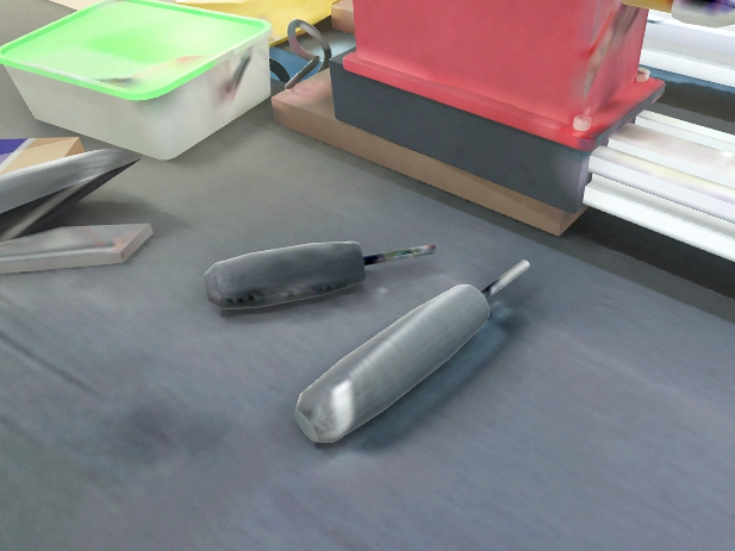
Relative to the camera, the spot at <64, 79> sits at a depth of 31 cm.
The green-lidded tub at <188, 117> lies at roughly 32 cm from the camera.
Looking through the camera, the spot at <585, 130> is about 22 cm away.
The camera is separated from the flat grey slab at <68, 249> by 26 cm.
In the depth comparison of the spot at <460, 151> and the spot at <715, 225>, the closer one is the spot at <715, 225>.
The nearer to the camera, of the spot at <203, 5> and the spot at <515, 113>, is the spot at <515, 113>.
Measured point to point, the flat grey slab at <68, 249> and the green-lidded tub at <188, 117> are 9 cm apart.
The 3D distance between the spot at <203, 5> and the spot at <460, 151> comes to 25 cm.
